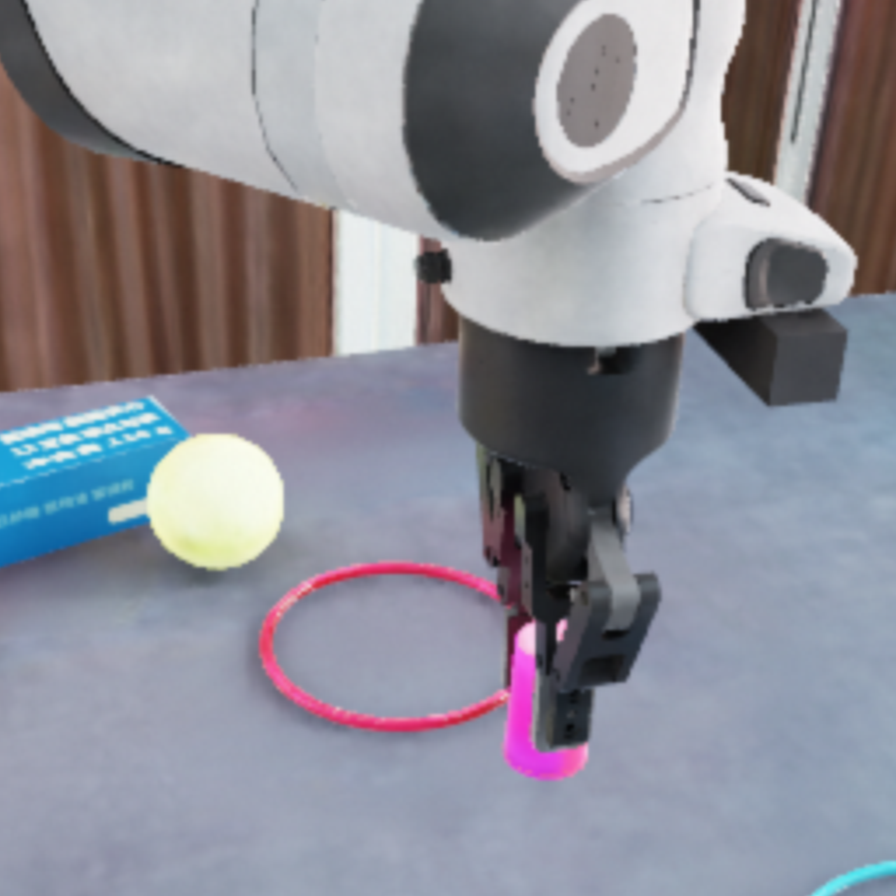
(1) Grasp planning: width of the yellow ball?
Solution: ~6.5 cm
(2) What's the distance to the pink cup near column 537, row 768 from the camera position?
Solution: ~62.4 cm
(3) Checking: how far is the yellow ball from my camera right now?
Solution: ~77.9 cm
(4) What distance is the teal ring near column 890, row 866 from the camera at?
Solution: ~66.6 cm
